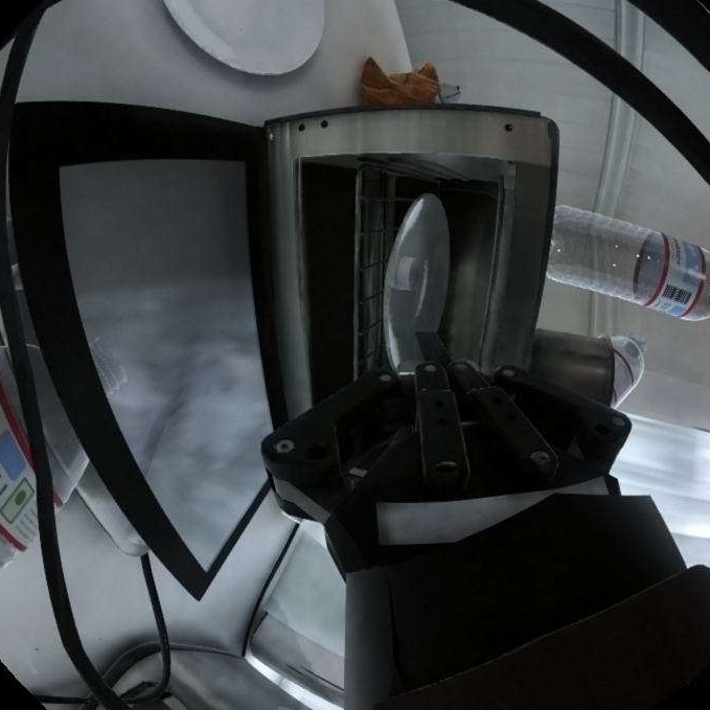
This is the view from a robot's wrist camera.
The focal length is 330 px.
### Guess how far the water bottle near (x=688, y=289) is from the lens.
15.2 centimeters.

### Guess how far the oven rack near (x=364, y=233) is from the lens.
20.9 centimeters.

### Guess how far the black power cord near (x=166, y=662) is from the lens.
13.0 centimeters.

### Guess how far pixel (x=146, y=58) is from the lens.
10.8 centimeters.

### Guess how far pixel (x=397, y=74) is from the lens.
31.4 centimeters.

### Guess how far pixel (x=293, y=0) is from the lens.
16.1 centimeters.

